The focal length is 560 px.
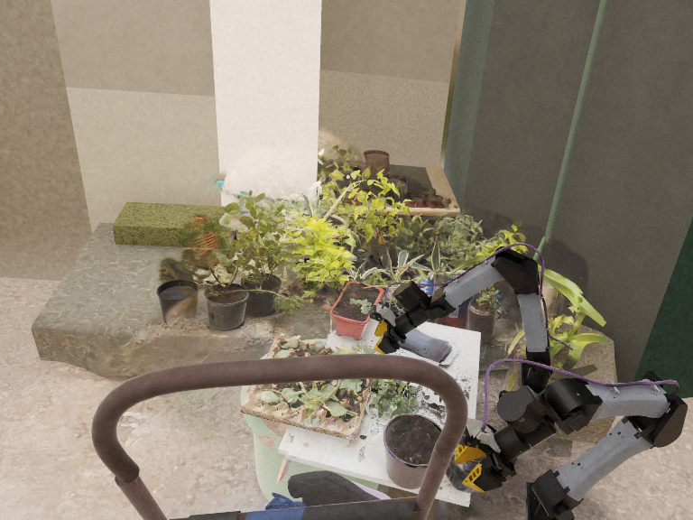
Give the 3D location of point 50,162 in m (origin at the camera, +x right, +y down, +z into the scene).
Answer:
(-1.372, -0.449, 2.602)

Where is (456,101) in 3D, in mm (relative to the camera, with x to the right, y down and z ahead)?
(586, -846, 3000)

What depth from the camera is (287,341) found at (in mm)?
1659

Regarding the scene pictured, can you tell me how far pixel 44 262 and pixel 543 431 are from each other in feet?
8.67

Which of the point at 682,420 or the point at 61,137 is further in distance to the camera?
the point at 61,137

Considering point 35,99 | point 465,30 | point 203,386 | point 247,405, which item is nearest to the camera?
point 203,386

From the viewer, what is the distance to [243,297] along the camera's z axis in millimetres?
2097

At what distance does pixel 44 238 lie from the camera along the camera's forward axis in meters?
2.78

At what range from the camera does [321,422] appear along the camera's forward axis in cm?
142.2

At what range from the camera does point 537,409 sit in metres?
0.99

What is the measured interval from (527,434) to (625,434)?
0.869 ft

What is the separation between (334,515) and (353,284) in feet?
3.43

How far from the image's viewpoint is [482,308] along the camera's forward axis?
214.9cm

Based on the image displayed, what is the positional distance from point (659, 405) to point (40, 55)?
257.3cm

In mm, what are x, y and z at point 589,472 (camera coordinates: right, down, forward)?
(502, 438, 1158)

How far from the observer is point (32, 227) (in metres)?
2.76

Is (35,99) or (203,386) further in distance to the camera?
(35,99)

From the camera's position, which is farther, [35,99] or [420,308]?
[35,99]

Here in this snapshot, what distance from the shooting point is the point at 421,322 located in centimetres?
164.2

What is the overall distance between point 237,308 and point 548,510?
126.3 cm

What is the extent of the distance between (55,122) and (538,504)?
2432 millimetres

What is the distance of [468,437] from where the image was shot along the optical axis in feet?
3.35

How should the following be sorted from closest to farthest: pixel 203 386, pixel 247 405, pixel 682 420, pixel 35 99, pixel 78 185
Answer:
pixel 203 386
pixel 682 420
pixel 247 405
pixel 35 99
pixel 78 185
